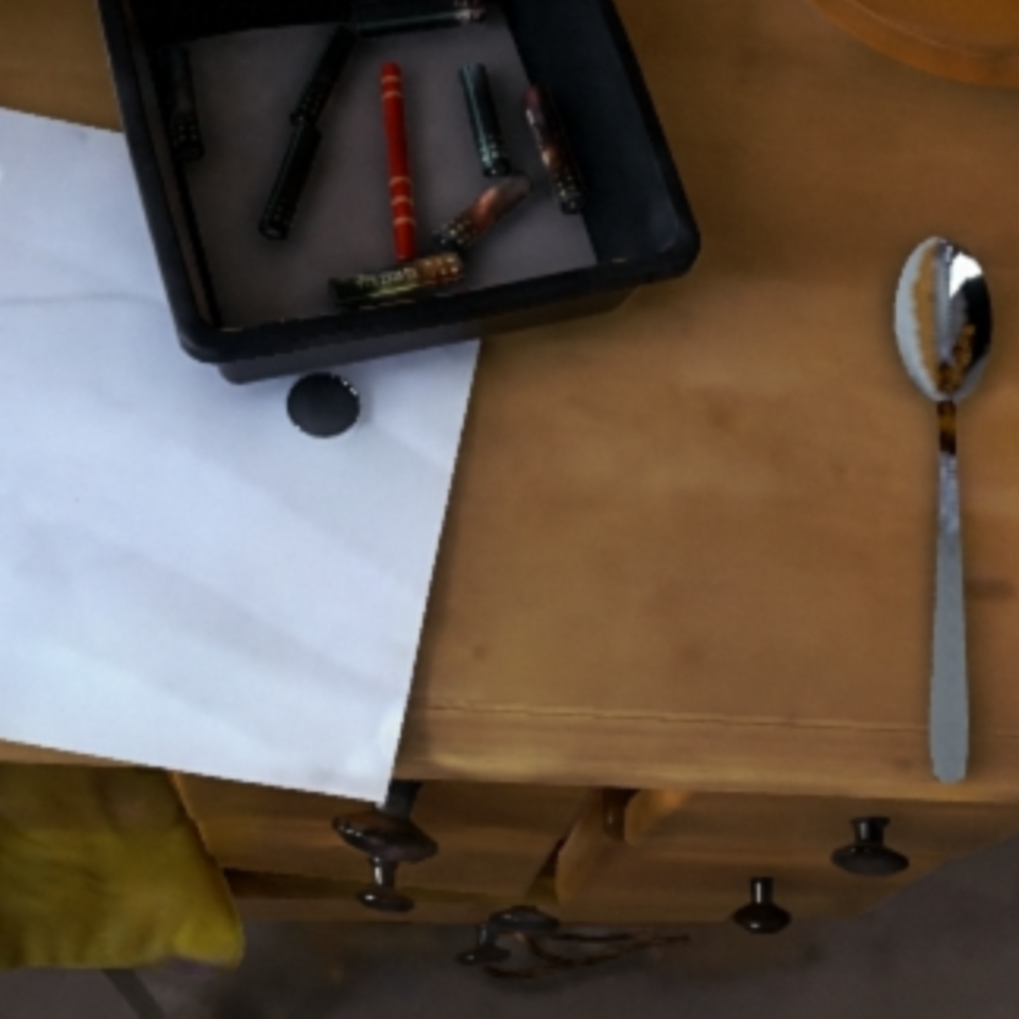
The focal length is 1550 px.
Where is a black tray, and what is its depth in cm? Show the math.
Pixel: (263, 52)
Edge pixels: (130, 162), (636, 61)
Apparent span = √((636 − 130)² + (162 − 61)²) = 516 px
Actual span ≈ 17.4 cm
Distance = focal length × actual span ÷ apparent span = 1550 × 17.4 ÷ 516 = 52.3 cm
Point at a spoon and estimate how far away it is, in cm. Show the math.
Pixel: (948, 304)
Edge pixels: (944, 236), (944, 782)
Apparent span = 782 − 236 = 546 px
Actual span ≈ 20.0 cm
Distance = focal length × actual span ÷ apparent span = 1550 × 20.0 ÷ 546 = 56.8 cm
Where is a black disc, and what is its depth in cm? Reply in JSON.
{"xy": [326, 399], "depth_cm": 52.1}
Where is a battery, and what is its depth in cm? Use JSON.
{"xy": [411, 14], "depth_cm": 57.5}
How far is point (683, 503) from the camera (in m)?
0.533
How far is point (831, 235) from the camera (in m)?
0.587
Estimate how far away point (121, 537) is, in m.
0.493
